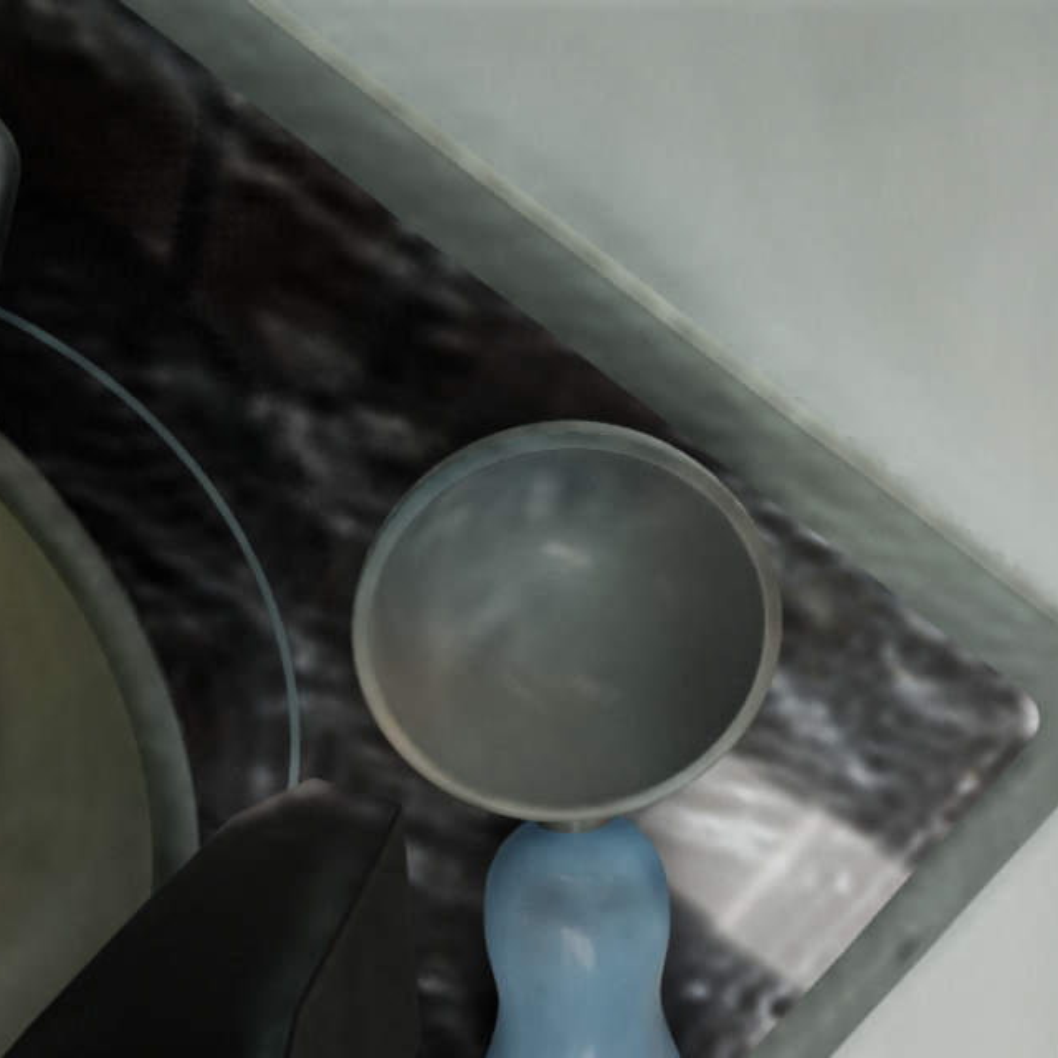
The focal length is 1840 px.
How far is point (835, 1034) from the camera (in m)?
0.194
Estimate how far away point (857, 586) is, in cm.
18.0
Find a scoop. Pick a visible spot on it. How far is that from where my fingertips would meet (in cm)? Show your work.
Where the fingertips would meet: pixel (737, 923), depth ≈ 13.7 cm
Scoop: pixel (536, 559), depth ≈ 17.7 cm
Ahead = object depth - fingertip depth = 17.7 - 13.7 = 4.0 cm
Right of the fingertips ≈ -2.0 cm
Down from the fingertips ≈ -2.7 cm
Distance = √(ahead² + right² + down²) = √(4.0² + (-2.0)² + (-2.7)²) = 5.2 cm
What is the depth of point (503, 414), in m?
0.175
